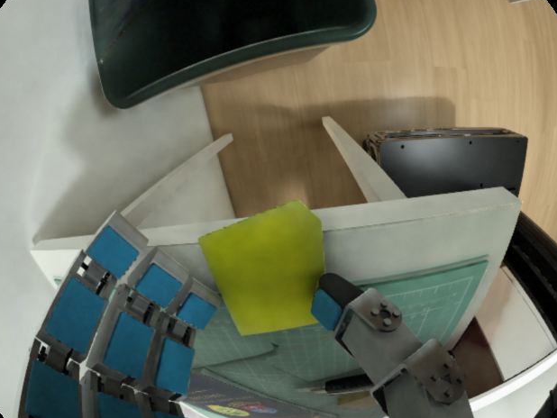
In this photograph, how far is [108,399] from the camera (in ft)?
0.19

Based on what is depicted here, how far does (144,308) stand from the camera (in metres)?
0.11

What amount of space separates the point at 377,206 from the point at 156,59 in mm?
514

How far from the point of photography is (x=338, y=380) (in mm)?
208

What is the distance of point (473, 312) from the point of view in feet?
0.51

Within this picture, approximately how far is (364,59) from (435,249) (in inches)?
33.73

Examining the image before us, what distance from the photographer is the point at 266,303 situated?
0.15m

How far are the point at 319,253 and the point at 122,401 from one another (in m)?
0.13

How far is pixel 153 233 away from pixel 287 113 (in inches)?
31.50

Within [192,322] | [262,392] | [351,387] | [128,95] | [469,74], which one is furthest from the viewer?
[469,74]

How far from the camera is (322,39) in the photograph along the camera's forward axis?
25.5cm

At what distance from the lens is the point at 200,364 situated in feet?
0.74

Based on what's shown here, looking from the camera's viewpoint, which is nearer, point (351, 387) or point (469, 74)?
point (351, 387)

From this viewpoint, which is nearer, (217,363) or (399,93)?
(217,363)

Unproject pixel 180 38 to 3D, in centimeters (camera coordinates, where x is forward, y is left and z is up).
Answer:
(44.0, 23.9, 42.1)

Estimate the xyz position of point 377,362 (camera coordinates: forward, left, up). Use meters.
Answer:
(0.088, -0.047, -0.072)

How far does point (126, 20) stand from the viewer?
0.29 m
